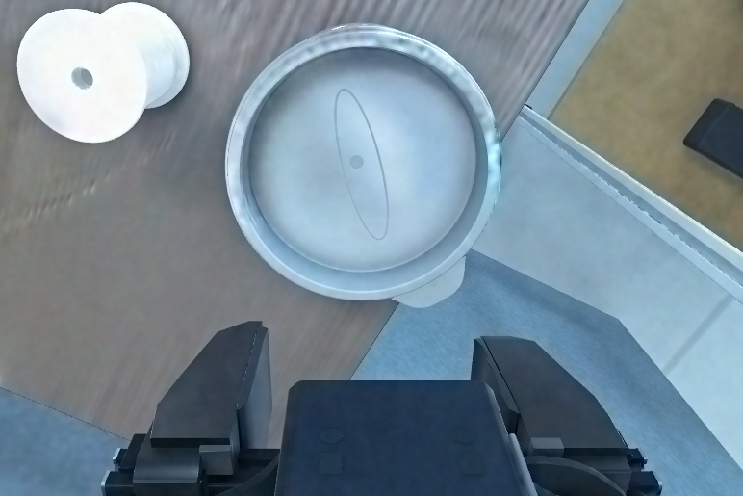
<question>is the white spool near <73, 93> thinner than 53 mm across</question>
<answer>Yes.</answer>
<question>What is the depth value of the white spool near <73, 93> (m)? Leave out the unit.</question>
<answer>0.157</answer>
